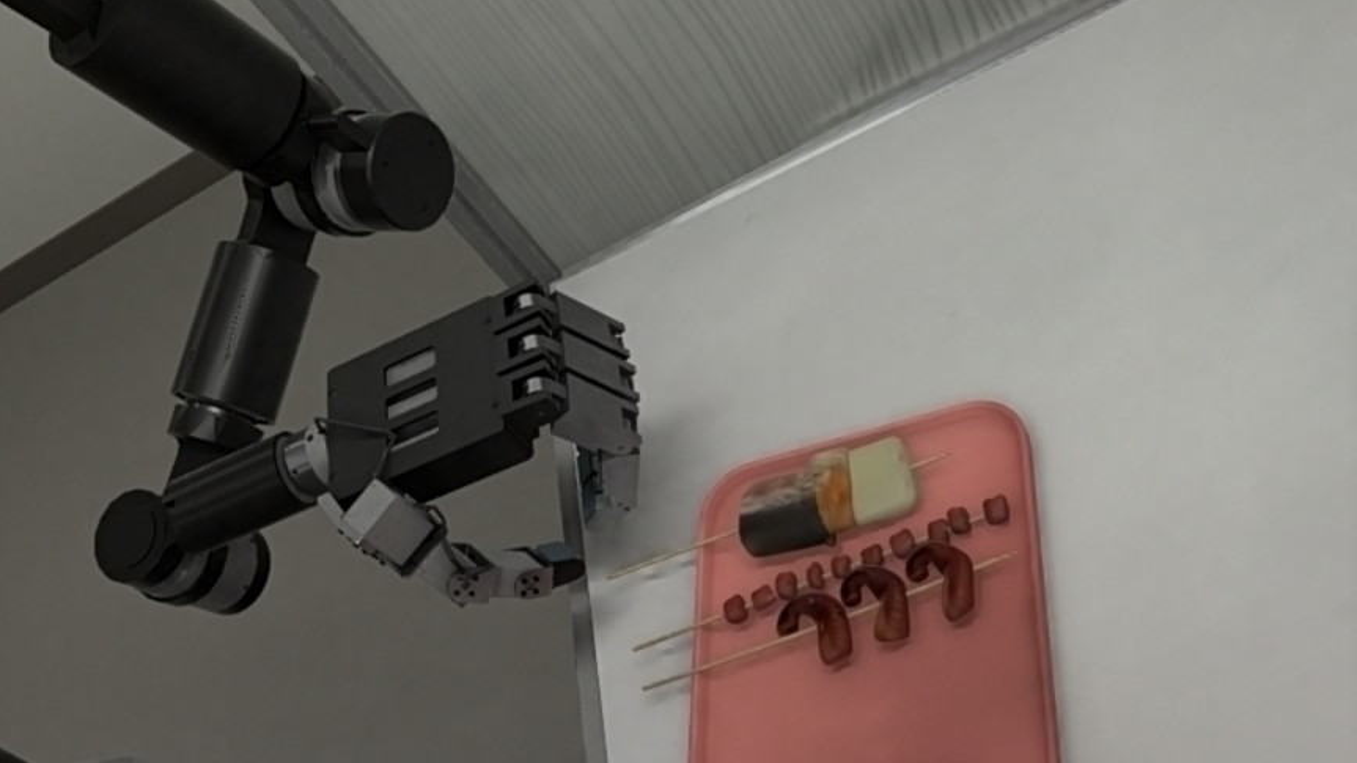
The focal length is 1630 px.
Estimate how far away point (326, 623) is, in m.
2.376
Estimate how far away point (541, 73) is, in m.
1.194
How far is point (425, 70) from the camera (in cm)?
118.5
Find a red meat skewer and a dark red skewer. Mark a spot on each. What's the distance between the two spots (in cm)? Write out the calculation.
Red meat skewer: pixel (766, 597), depth ≈ 97.4 cm
Dark red skewer: pixel (958, 604), depth ≈ 89.5 cm
Gap across the image ≈ 9.5 cm
Depth gap = 97.4 - 89.5 = 7.9 cm
Straight-line distance = √(gap across the image² + depth gap²) = √(9.5² + 7.9²) = 12.4 cm
